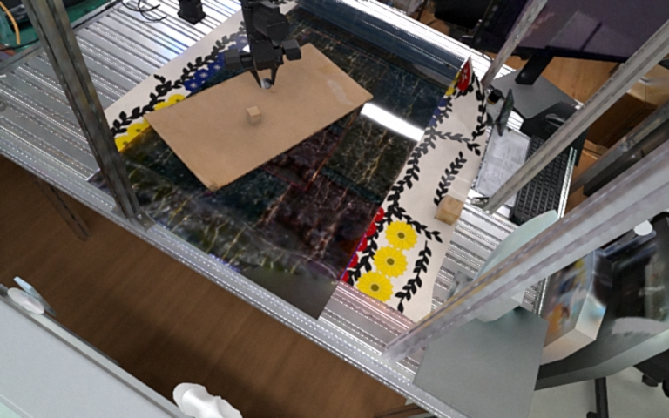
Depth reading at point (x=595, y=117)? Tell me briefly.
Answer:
Point (x=595, y=117) is at a depth of 29.8in.
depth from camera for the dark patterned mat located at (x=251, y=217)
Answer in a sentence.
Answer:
From the look of it, the dark patterned mat located at (x=251, y=217) is 36.4in from the camera.
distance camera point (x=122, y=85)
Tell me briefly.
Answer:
The z-distance from the camera to point (x=122, y=85) is 41.6in.
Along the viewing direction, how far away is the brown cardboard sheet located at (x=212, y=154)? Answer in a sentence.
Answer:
The distance from the camera to the brown cardboard sheet located at (x=212, y=154) is 38.8in.
